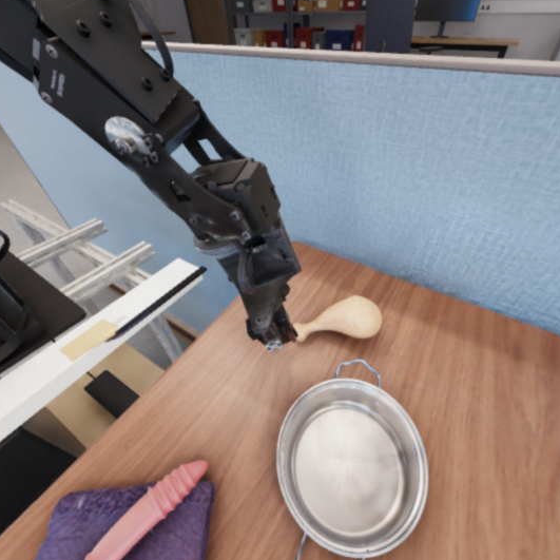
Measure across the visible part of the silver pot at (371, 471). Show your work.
Physical size ~ 9.8 cm
Edges: (278, 477), (424, 450)
Size in pixels = sqrt((424 - 278)**2 + (477 - 450)**2) = 148 px
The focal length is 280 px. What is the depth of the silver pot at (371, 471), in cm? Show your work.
Depth = focal length * physical size / size in pixels = 280 * 9.8 / 148 = 18.5 cm
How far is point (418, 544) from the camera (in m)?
0.173
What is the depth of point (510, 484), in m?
0.196
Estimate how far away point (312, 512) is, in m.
0.183
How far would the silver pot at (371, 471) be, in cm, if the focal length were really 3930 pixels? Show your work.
Depth = focal length * physical size / size in pixels = 3930 * 9.8 / 148 = 260.2 cm
